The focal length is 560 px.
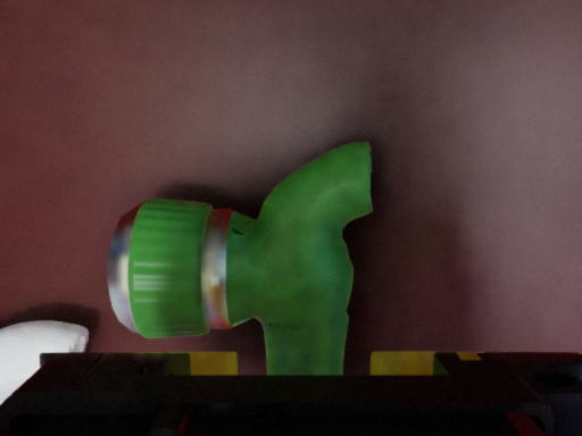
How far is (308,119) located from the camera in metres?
0.18

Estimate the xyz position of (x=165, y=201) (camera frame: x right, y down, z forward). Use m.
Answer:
(-0.037, -0.005, 0.166)

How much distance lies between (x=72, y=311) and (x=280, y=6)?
13.1 centimetres

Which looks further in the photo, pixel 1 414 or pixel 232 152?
pixel 232 152

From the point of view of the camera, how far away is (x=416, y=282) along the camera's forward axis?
0.594 ft

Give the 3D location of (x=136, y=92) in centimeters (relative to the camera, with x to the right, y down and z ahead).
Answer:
(-5.1, -4.2, 18.5)

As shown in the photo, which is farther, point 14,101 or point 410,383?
point 14,101

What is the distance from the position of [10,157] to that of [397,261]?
0.14 metres

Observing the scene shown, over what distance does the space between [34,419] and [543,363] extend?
78 mm

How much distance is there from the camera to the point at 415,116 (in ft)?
0.56

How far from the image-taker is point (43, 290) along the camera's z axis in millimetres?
206

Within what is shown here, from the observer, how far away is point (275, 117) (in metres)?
0.18

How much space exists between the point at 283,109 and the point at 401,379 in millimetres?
118

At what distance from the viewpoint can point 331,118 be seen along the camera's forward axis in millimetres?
175

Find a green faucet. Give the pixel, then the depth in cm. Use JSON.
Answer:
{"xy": [158, 243], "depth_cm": 15.2}

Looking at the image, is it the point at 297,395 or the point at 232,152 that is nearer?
the point at 297,395

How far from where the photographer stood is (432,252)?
17.8 cm

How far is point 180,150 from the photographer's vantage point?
0.19m
